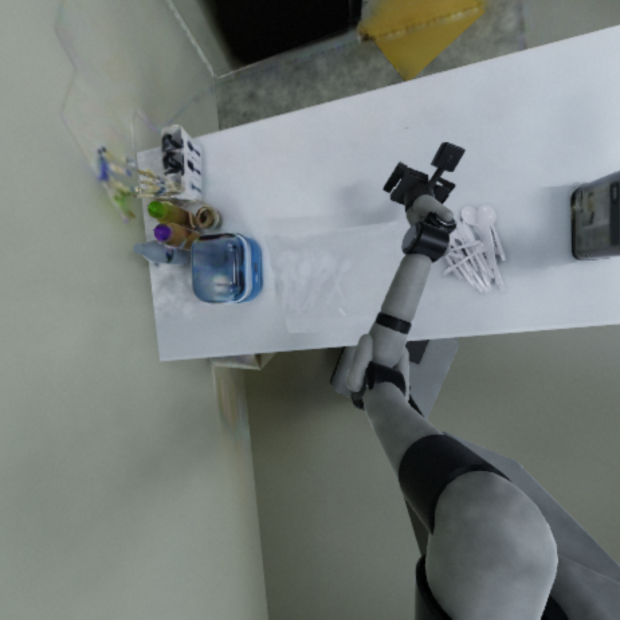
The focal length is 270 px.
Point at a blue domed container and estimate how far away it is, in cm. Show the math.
Location: (223, 266)
Opposite edges: (219, 233), (219, 302)
Span in pixels = 302 - 233 = 69 px
Real span ≈ 18.3 cm
Distance = focal length × real span / span in pixels = 270 × 18.3 / 69 = 71.6 cm
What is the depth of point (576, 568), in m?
0.264
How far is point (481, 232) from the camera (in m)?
0.704
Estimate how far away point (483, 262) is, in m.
0.701
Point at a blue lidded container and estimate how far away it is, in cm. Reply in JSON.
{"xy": [254, 271], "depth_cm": 78.0}
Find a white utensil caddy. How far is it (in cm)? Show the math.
Location: (187, 150)
Opposite edges: (167, 195), (172, 124)
Span in pixels = √((172 - 167)² + (195 - 124)²) = 71 px
Real span ≈ 20.3 cm
Distance = focal length × real span / span in pixels = 270 × 20.3 / 71 = 77.2 cm
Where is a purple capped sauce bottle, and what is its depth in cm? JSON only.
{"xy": [184, 236], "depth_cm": 76.0}
